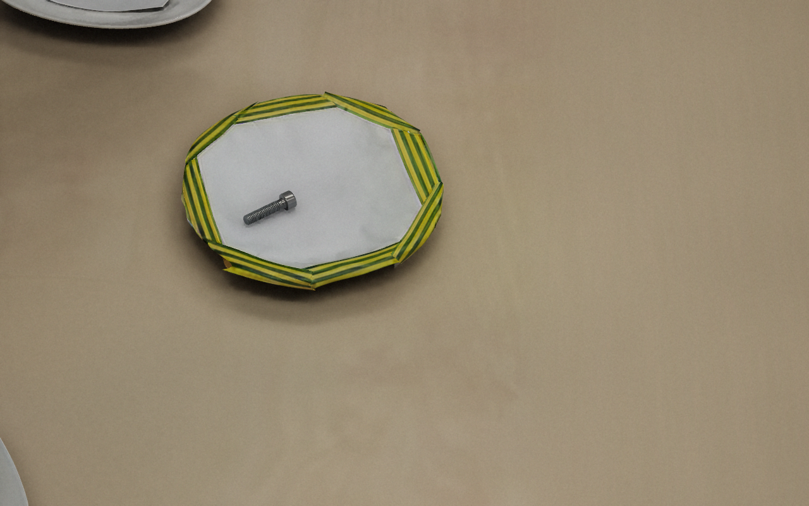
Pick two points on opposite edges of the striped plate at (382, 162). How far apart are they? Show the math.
Real span ≈ 14.3 cm
Opposite edges: (189, 222), (432, 155)
Apparent span = √((432 − 189)² + (222 − 155)²) = 252 px
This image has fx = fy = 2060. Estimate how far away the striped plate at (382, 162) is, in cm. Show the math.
Depth = focal length × real span ÷ apparent span = 2060 × 14.3 ÷ 252 = 116.9 cm
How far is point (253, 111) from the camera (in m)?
1.18
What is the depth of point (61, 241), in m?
1.14
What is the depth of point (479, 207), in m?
1.17
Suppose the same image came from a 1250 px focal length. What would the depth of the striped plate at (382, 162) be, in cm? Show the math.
Depth = focal length × real span ÷ apparent span = 1250 × 14.3 ÷ 252 = 70.9 cm
